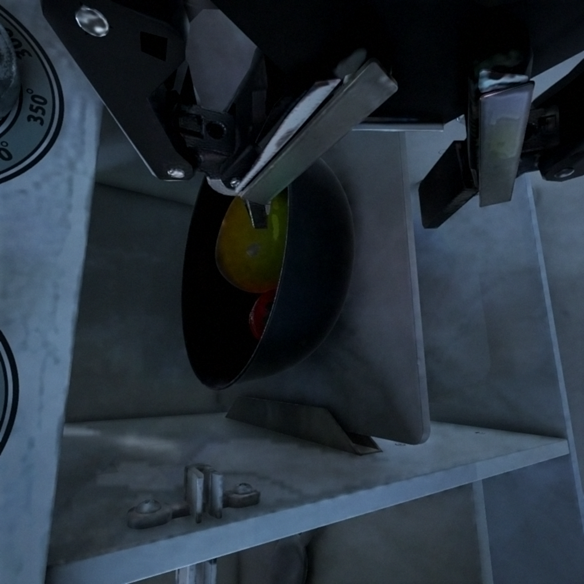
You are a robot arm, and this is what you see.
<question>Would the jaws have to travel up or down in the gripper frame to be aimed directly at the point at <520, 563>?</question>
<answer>Move the gripper down.</answer>
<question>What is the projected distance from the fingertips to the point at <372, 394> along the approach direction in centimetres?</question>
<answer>Approx. 4.6 centimeters.</answer>
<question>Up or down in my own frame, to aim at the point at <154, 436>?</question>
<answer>The answer is down.</answer>
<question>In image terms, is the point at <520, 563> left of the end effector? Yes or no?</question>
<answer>no</answer>
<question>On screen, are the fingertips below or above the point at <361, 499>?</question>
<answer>The fingertips appear above the point at <361, 499> in the photo.</answer>
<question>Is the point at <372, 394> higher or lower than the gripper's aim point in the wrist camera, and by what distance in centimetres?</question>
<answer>Moving 8.6 centimeters down aligns it.</answer>
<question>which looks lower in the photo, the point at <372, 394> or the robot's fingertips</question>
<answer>The point at <372, 394> is lower in the photo.</answer>
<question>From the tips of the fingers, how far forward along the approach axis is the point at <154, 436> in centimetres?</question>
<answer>Something like 11.0 centimeters.</answer>
